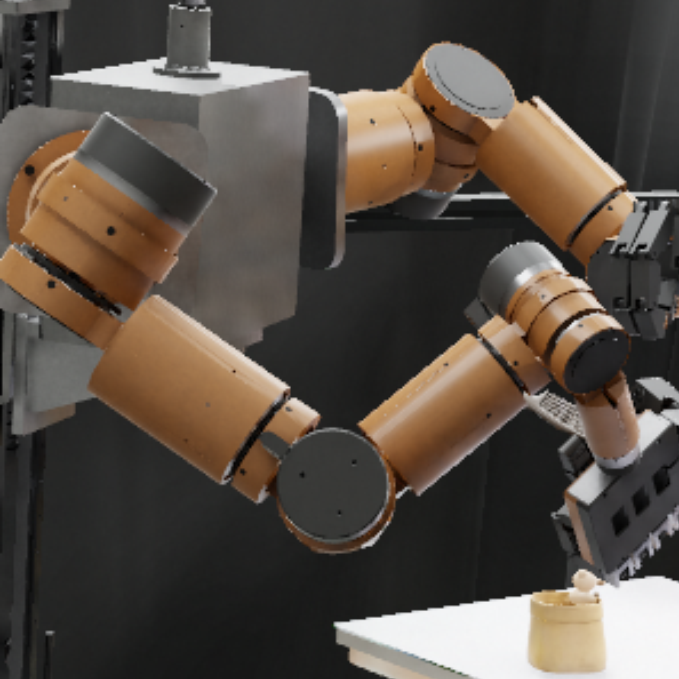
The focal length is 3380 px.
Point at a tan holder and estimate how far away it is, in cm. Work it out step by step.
Pixel: (579, 650)
Edges: (528, 621), (602, 621)
Span in pixels = 602 - 528 = 74 px
True span ≈ 7.7 cm
Distance = focal length × true span / span in pixels = 3380 × 7.7 / 74 = 351.7 cm
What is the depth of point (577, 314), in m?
3.079
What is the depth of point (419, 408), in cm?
307.0
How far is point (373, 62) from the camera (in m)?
4.541
